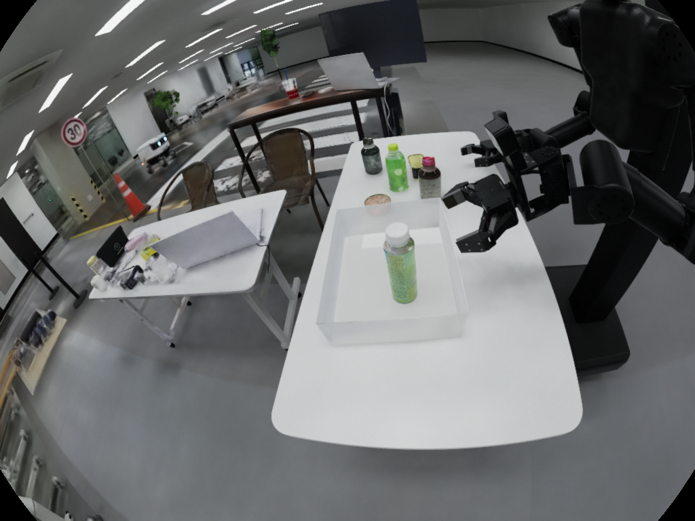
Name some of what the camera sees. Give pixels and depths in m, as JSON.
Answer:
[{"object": "chair", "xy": [290, 148], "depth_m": 1.904}, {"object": "green bottle", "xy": [396, 169], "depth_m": 0.794}, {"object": "white capped bottle", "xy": [402, 277], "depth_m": 0.500}, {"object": "dark bottle", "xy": [432, 186], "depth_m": 0.736}, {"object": "laptop", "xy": [203, 241], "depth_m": 0.889}]

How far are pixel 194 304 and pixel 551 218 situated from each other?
8.910ft

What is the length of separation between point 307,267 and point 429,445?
1.558 metres

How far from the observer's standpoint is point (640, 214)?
0.835ft

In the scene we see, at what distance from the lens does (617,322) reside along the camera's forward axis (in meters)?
0.835

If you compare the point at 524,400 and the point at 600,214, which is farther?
the point at 524,400

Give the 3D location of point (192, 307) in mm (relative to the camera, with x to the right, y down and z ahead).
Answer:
(-1150, 350, 1834)

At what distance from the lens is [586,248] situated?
4.584 feet

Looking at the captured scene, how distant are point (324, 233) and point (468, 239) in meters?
0.486

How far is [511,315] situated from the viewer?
486mm

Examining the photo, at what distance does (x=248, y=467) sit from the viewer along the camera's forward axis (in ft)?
3.319

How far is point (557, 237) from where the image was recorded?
152.8cm

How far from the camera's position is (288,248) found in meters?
2.037

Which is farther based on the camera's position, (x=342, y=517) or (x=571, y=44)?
(x=342, y=517)

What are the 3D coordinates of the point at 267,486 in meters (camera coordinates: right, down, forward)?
(-0.363, 1.023, 0.935)

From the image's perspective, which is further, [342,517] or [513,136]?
[342,517]

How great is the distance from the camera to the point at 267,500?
34.90 inches

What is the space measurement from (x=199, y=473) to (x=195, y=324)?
3.325 ft
